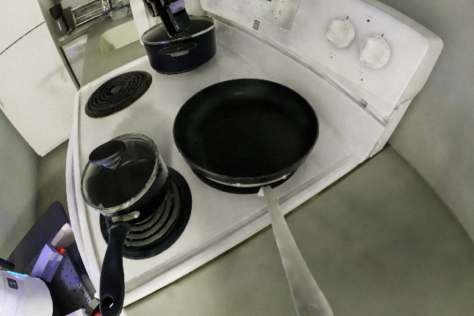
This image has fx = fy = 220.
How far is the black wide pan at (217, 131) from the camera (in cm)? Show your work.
True size ~ 26.9 cm
Edge pixels: (172, 133), (318, 133)
Size in pixels = 318 - 172 = 146 px
Distance = focal length * true size / size in pixels = 220 * 26.9 / 146 = 40.5 cm
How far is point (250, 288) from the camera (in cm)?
29.8
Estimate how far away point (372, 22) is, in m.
0.250
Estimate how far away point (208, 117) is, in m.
0.455
